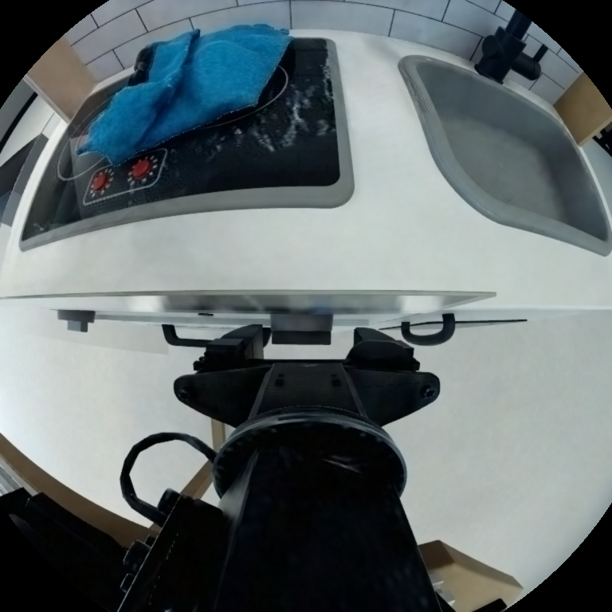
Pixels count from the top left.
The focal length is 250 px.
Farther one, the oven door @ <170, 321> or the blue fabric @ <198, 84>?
The oven door.
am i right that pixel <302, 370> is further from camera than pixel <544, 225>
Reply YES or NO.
NO.
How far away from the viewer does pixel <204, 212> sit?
4.4 inches.
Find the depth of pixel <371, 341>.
3.5 inches.
